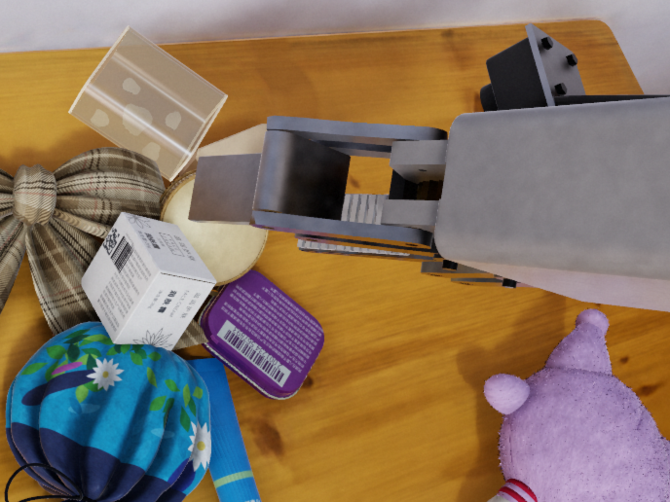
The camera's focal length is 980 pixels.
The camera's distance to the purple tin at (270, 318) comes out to 451 mm.
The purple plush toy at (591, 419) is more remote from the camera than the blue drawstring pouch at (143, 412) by 96 mm.
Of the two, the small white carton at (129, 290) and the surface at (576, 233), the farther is the small white carton at (129, 290).
